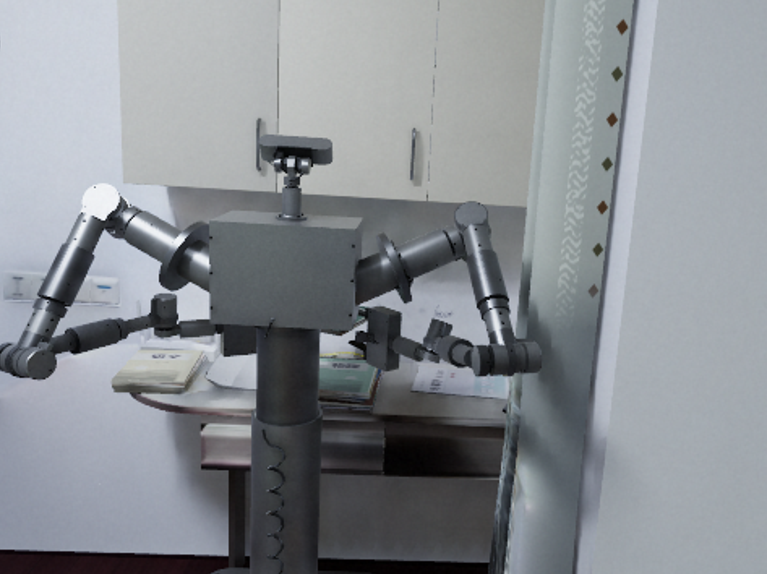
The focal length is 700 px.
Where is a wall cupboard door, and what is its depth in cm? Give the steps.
Location: (372, 23)
Endpoints: (278, 51), (434, 59)
Apparent size = √((434 − 278)² + (59 − 51)²) = 156 px
Physical size ≈ 39.8 cm
Depth = focal length × physical size ÷ apparent size = 700 × 39.8 ÷ 156 = 178.6 cm
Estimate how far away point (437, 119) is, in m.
1.844
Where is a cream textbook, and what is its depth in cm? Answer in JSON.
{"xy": [180, 367], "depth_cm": 198.2}
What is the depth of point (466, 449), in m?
1.895
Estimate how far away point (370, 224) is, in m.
2.197
